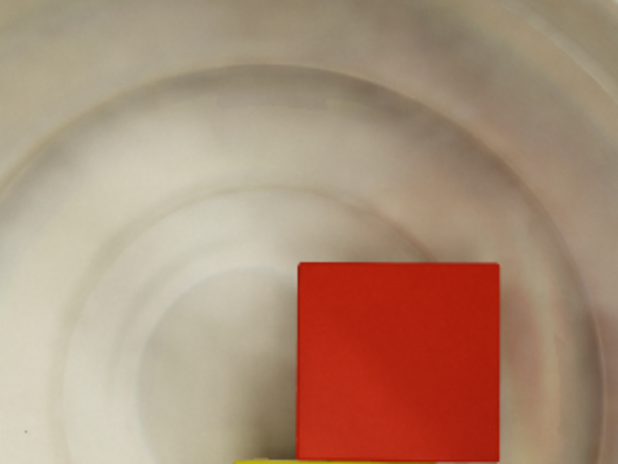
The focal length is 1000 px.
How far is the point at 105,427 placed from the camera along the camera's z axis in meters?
0.175

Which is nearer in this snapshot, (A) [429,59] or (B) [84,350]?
(A) [429,59]

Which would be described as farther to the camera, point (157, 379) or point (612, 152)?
point (157, 379)

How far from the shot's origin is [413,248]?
0.577 feet

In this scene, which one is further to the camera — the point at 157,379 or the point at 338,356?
the point at 157,379

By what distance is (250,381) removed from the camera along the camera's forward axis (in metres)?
0.173

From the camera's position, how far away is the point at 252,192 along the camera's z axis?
177 millimetres

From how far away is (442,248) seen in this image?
17.4 cm

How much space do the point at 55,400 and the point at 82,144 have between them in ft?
0.147

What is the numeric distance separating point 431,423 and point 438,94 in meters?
0.052

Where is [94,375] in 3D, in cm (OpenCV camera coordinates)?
(-3.8, 2.5, 17.5)

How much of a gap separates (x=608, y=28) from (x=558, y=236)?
0.158 feet

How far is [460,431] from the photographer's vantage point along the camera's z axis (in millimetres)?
142

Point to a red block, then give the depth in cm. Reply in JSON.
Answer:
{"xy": [367, 352], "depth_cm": 14.4}

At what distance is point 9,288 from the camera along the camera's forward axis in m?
0.172

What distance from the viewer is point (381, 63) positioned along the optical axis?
0.159 m

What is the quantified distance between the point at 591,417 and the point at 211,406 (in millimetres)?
65

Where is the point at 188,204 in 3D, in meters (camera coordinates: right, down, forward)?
(-0.021, -0.005, 0.177)
